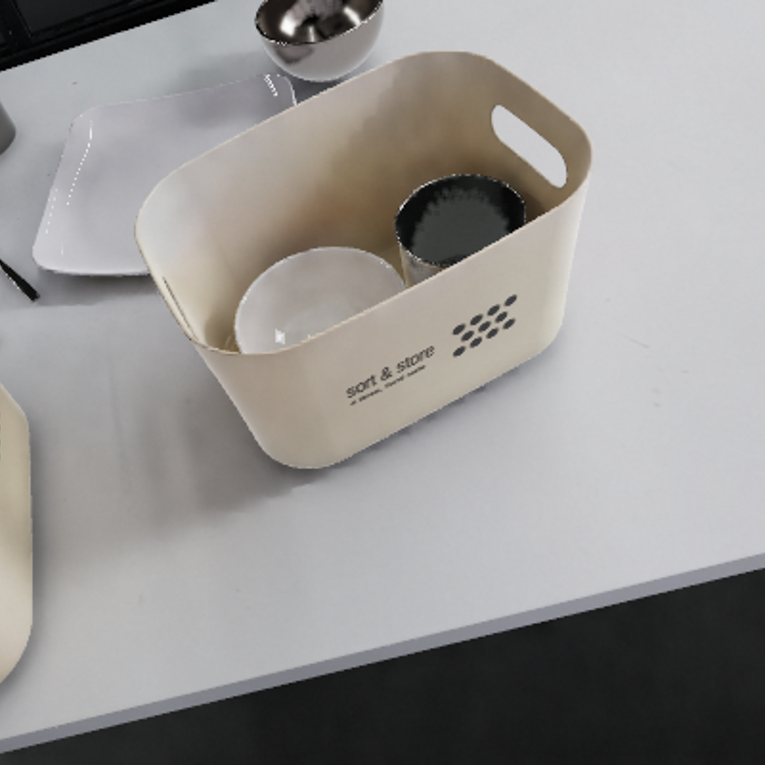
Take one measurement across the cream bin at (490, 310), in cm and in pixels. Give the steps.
True span ≈ 28.5 cm
Edge pixels: (196, 348), (588, 136)
Span in pixels = sqrt((588 - 196)^2 + (348 - 136)^2) = 446 px
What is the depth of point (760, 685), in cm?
104.0
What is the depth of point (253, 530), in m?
0.503
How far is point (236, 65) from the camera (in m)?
0.812
